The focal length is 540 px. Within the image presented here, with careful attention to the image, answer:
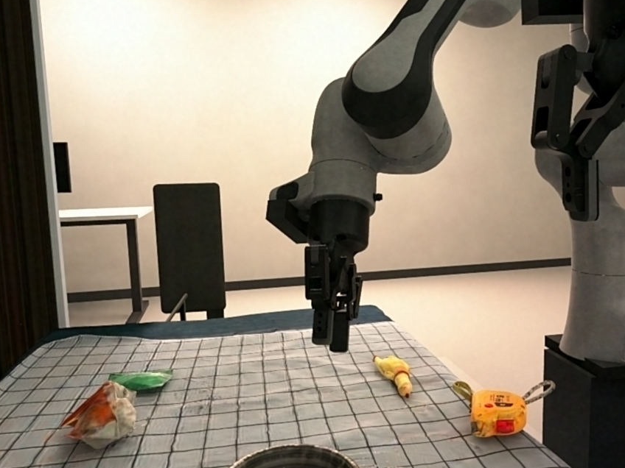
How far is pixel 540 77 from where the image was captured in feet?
1.05

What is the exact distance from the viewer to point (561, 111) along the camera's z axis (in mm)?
306

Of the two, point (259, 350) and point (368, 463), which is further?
point (259, 350)

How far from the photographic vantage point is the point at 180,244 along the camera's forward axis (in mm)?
1901

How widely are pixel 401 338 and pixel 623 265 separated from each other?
1.366ft

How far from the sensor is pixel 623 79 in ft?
1.01

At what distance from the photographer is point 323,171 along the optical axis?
65.5 cm

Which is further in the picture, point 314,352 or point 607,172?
point 314,352

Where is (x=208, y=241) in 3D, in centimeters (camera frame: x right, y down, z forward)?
(-35.1, 2.7, 190.7)

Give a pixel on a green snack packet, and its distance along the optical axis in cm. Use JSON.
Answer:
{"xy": [135, 380], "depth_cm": 85.0}

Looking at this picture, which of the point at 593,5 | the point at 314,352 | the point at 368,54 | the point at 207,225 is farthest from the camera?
the point at 207,225

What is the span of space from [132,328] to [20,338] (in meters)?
0.43

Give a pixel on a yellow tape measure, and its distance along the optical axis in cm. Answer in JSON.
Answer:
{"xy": [510, 407], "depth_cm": 64.1}

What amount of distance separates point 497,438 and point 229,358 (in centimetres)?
50.4

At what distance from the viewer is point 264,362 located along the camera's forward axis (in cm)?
94.7

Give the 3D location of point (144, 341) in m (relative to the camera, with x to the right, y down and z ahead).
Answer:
(-0.326, 0.210, 1.098)

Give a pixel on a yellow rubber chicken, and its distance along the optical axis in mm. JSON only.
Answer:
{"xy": [396, 366], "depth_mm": 830}

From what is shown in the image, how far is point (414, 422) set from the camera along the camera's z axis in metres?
0.69

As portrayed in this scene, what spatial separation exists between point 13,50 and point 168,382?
1029 mm

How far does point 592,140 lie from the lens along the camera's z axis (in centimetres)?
31.0

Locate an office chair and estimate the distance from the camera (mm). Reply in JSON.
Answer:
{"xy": [199, 268], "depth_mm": 1915}
